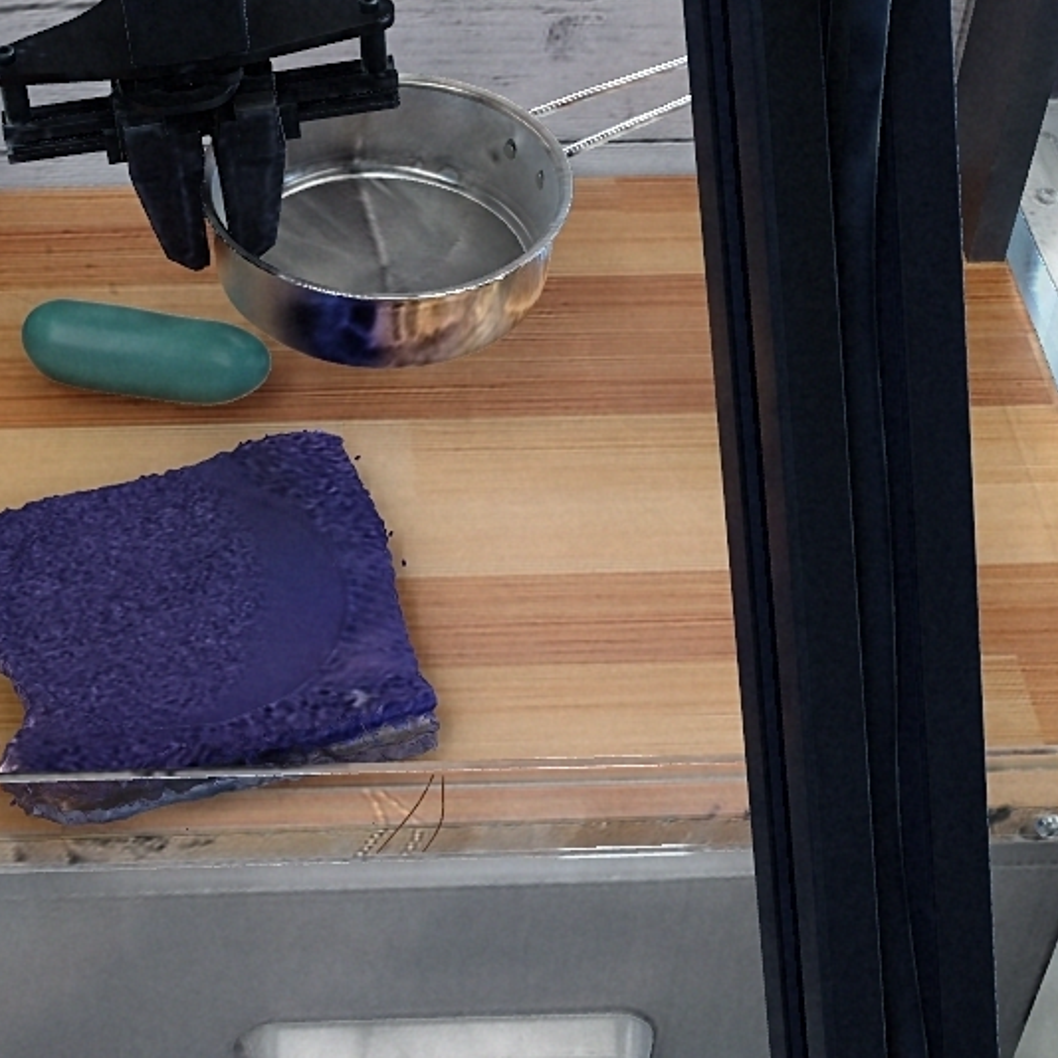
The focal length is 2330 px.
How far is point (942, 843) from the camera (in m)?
0.247
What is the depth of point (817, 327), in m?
0.226
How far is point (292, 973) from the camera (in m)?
0.626
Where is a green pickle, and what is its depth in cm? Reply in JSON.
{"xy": [141, 337], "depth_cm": 63.7}
